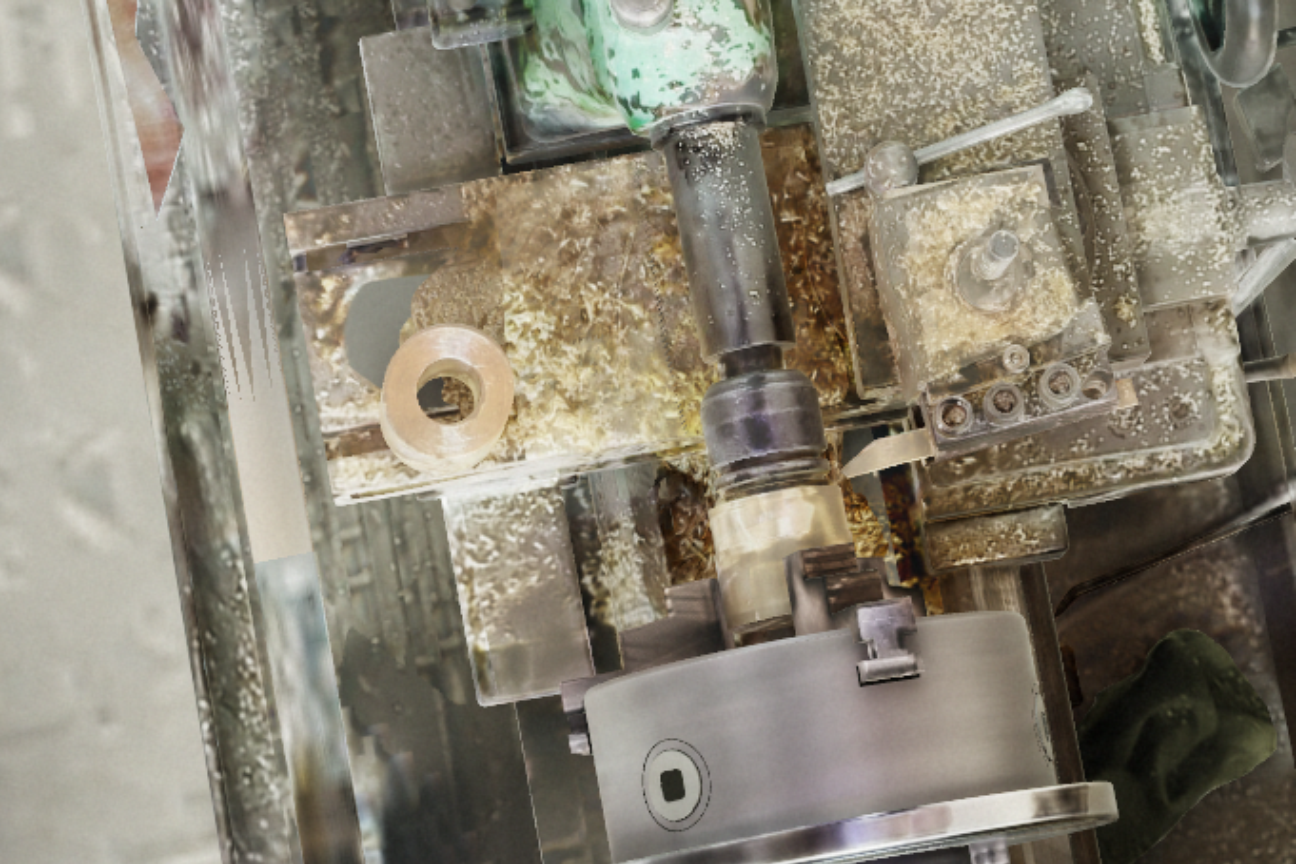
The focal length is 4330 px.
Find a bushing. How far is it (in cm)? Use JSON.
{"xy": [419, 448], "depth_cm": 167.6}
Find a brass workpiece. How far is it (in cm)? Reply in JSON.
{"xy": [811, 520], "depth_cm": 162.3}
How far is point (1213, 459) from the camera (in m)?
1.758
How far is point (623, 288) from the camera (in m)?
1.727
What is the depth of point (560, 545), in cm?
175.8
